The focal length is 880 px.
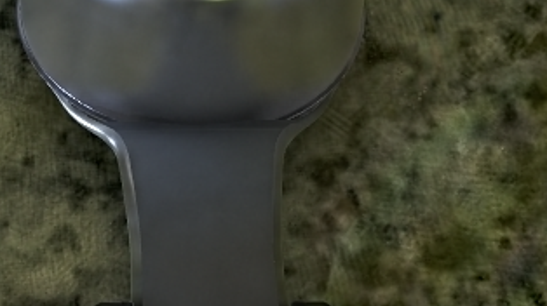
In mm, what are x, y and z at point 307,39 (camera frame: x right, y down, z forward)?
(6, -20, 154)

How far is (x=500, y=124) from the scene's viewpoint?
199 mm

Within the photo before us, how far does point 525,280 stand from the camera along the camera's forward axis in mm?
192

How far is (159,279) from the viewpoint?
0.142m

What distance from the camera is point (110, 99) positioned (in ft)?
0.519

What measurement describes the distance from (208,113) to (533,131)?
0.080 m

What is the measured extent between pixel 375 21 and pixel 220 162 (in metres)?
0.065

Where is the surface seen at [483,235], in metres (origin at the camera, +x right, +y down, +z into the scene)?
(0.044, 0.017, 0.193)

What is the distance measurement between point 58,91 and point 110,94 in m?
0.014

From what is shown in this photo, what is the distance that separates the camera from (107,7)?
14.2cm

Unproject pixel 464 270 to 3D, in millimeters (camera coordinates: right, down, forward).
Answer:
(40, 25, 191)

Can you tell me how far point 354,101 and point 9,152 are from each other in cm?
7.6

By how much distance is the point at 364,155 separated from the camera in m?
0.194

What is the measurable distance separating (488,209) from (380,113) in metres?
0.030

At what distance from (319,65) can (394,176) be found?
0.134 feet

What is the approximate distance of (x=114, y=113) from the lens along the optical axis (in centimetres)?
16.1

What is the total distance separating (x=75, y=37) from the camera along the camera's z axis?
0.151 m

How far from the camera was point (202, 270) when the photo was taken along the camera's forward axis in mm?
143
